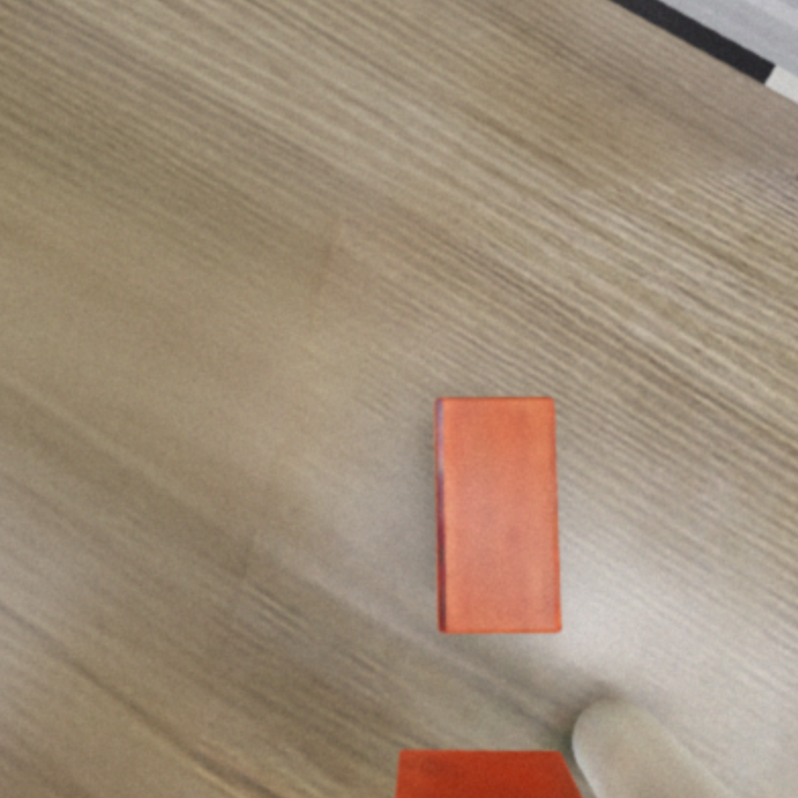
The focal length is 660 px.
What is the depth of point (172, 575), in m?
0.22
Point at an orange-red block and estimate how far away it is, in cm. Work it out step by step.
Pixel: (520, 505)
Edge pixels: (496, 397), (499, 632)
Size in the image = √((499 - 496)² + (632 - 397)²) = 235 px
Physical size ≈ 5.9 cm
Depth = focal length × physical size / size in the image = 660 × 5.9 / 235 = 16.6 cm
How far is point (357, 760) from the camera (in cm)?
21.6
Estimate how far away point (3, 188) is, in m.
0.23
